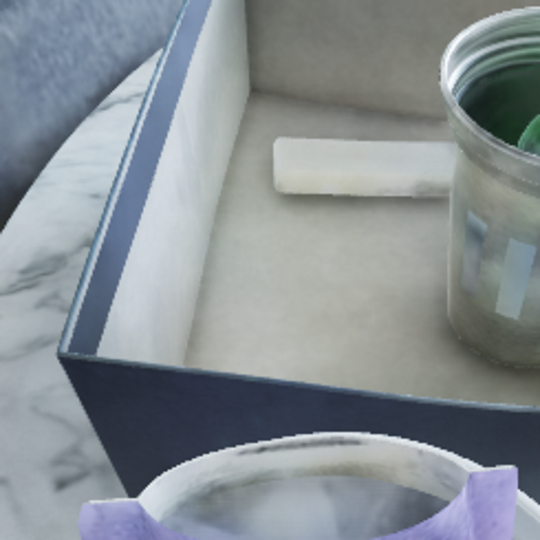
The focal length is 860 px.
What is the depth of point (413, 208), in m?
0.449
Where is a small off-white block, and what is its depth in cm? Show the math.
Position in the image: (419, 159)
Edges: (363, 195), (365, 141)
Span in the image = sqrt((365 - 363)**2 + (195 - 141)**2) = 54 px
Physical span ~ 2.9 cm
Distance = focal length * physical span / span in the image = 860 * 2.9 / 54 = 46.2 cm
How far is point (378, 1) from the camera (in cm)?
43.8
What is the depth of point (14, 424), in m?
0.383
